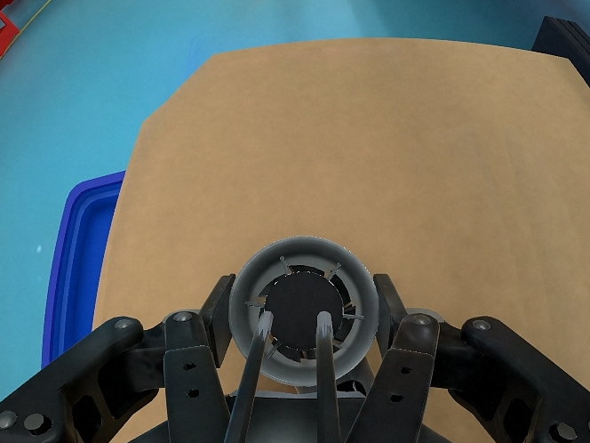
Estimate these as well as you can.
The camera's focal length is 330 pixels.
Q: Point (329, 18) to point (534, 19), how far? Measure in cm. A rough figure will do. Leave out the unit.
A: 90
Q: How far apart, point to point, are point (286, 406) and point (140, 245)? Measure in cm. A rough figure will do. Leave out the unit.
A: 18
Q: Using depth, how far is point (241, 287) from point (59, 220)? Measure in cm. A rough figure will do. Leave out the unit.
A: 92
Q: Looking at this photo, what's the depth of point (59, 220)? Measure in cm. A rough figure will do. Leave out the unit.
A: 78
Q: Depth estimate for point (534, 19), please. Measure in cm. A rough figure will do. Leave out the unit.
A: 98
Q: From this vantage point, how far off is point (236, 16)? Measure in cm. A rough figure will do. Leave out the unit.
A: 112
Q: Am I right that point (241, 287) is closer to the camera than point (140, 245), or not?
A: yes
